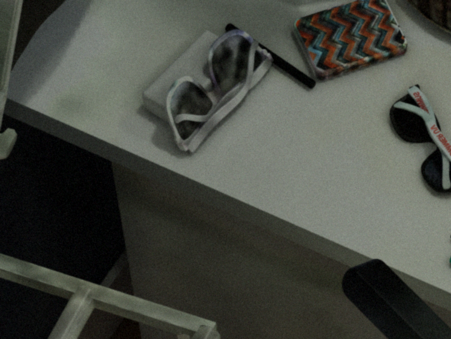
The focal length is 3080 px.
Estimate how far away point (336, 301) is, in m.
3.414
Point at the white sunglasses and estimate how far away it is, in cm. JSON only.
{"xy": [188, 104], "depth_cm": 325.8}
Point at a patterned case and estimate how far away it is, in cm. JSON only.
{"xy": [336, 39], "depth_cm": 331.9}
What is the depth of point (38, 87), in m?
3.314
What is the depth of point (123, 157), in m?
3.277
